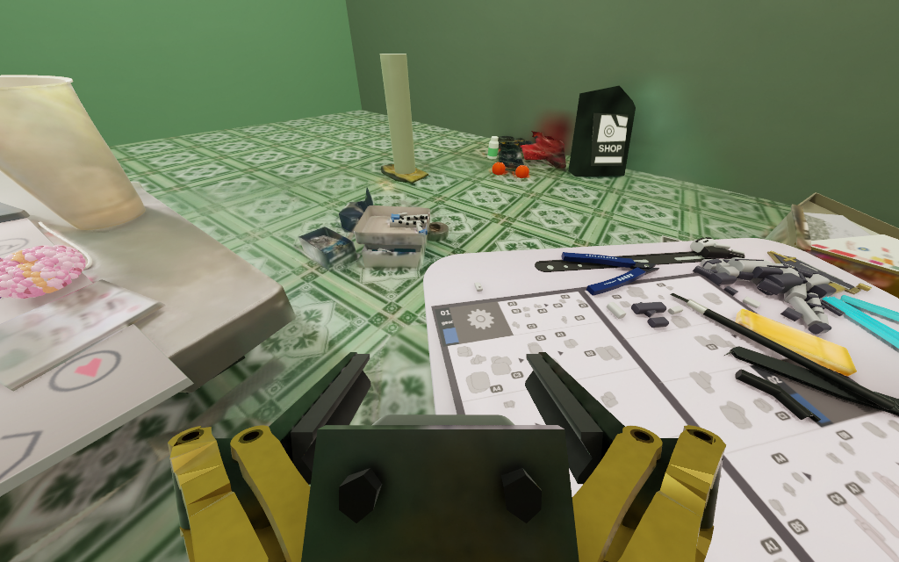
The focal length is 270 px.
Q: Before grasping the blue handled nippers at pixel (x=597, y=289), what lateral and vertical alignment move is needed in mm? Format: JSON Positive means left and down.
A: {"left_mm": -178, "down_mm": -21}
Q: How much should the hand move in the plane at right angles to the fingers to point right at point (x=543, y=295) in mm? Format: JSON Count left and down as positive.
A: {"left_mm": -114, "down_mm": -13}
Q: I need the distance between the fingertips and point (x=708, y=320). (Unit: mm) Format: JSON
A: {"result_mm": 317}
